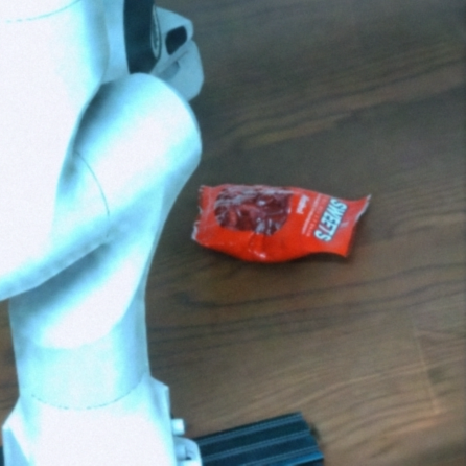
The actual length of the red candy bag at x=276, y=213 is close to 0.16 metres.
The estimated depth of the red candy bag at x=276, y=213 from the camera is 2.58 metres.
